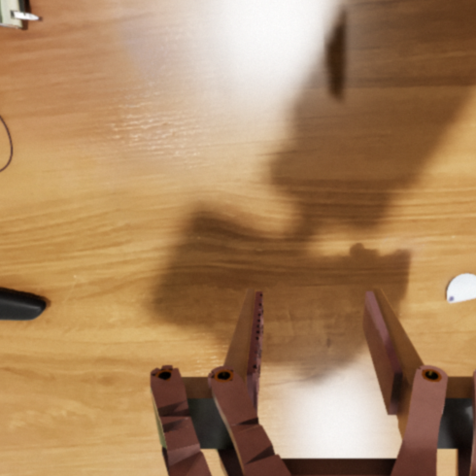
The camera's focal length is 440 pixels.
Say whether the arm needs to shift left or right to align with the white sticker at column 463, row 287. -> Right!
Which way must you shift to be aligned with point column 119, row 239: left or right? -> Left, I think.
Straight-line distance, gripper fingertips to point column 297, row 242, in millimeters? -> 74 millimeters in a straight line.
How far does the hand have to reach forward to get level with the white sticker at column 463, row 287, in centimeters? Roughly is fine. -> I'd say 7 centimeters.
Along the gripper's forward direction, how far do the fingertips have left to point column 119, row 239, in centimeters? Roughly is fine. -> About 7 centimeters along the axis.
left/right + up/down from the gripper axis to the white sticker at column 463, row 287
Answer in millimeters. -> The gripper should go 100 millimeters to the right and 28 millimeters down.
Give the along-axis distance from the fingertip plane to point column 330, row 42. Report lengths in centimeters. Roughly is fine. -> Roughly 7 centimeters ahead of the tips.
